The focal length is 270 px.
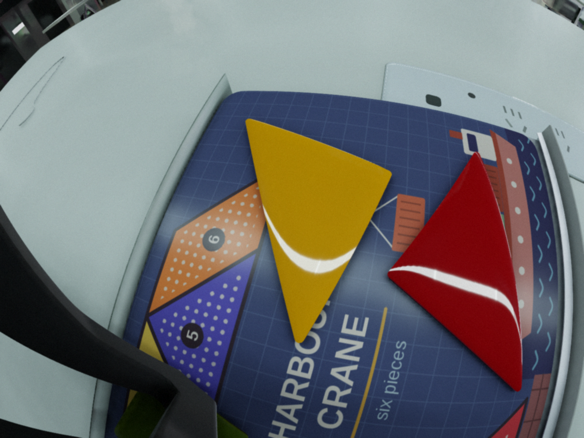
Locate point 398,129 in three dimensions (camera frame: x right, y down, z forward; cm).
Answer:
(4.0, -3.4, 9.1)

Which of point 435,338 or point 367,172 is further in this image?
point 367,172

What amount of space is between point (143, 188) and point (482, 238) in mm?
153

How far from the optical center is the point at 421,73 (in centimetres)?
14.1

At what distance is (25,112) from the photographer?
258mm

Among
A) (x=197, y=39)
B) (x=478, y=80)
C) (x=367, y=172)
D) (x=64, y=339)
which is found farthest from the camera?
(x=197, y=39)

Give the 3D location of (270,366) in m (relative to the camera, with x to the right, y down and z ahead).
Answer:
(-0.006, 0.040, 0.065)

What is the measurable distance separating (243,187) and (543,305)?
112 millimetres

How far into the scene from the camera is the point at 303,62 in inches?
6.30

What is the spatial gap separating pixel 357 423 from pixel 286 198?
0.227 ft

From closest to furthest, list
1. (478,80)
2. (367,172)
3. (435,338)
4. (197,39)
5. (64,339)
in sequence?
(64,339), (435,338), (367,172), (478,80), (197,39)

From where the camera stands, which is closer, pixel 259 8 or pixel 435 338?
pixel 435 338

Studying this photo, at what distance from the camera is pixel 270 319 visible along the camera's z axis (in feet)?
0.232

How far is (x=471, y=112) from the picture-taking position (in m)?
0.123

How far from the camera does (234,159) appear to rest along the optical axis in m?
0.095

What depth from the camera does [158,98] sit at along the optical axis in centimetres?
16.6

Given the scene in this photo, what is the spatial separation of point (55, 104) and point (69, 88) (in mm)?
28

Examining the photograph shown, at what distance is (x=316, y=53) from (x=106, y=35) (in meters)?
0.436

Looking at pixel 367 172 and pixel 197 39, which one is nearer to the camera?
pixel 367 172

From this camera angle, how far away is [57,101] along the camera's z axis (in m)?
0.223

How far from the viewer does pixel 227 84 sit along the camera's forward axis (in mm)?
114

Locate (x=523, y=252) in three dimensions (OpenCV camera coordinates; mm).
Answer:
(78, 11, 65)

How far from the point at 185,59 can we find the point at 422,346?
249mm
